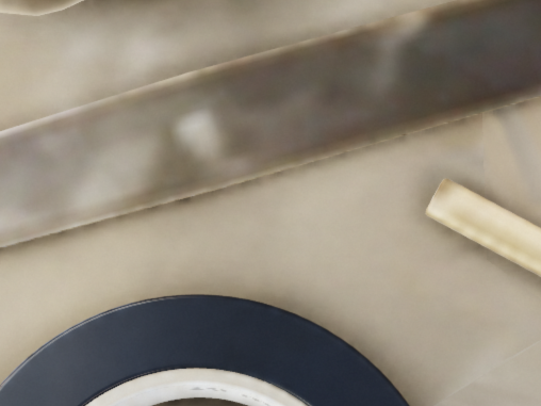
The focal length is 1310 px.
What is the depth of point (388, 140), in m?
0.17
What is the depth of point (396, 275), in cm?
16.4
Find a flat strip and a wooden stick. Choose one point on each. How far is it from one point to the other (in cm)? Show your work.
Flat strip: pixel (53, 195), depth: about 16.3 cm
Wooden stick: pixel (512, 229), depth: about 16.1 cm
Difference in the image plane: about 5.7 cm
Depth difference = 16.3 - 16.1 = 0.2 cm
Straight-line distance = sqrt(difference in the image plane^2 + depth difference^2) = sqrt(5.7^2 + 0.2^2) = 5.7 cm
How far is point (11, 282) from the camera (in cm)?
16.4
